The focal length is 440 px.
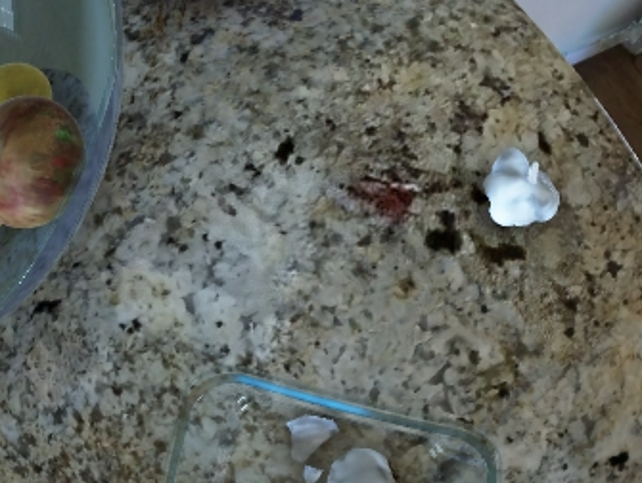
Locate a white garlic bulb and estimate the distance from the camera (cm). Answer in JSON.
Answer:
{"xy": [512, 181], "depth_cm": 23.8}

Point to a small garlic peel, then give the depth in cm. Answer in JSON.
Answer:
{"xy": [322, 430], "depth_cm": 24.0}

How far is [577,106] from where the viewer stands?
288 mm

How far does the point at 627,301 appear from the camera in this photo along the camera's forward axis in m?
0.253

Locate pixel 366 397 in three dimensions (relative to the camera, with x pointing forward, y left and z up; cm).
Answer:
(25.0, -2.7, -9.3)

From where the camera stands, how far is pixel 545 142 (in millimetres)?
281

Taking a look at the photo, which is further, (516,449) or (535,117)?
(535,117)

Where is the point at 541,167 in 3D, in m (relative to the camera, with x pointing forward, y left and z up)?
(0.277, -0.152, 0.053)

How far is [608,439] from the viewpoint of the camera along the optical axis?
0.232 metres

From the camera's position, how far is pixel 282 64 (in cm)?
30.4

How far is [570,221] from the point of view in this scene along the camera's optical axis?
26.8 cm

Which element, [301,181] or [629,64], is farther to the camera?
[629,64]

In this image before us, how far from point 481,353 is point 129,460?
0.784 ft

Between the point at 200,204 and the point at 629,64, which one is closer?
the point at 200,204

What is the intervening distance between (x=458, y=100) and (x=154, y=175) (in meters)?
0.219

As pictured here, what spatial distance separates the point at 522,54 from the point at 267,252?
245 millimetres

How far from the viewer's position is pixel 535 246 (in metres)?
0.265

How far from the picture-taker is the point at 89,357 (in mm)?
263

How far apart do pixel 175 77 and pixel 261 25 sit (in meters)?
0.077
